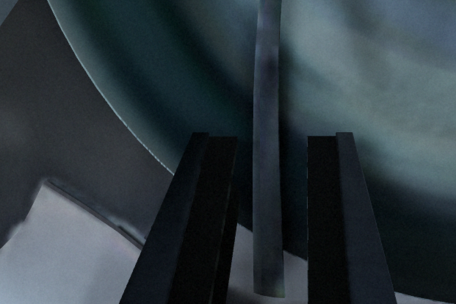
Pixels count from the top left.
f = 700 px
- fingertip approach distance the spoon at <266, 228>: 0.5 inches
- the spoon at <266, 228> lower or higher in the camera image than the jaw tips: lower
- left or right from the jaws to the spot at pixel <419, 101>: right
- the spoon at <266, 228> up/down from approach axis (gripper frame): down 1.1 inches
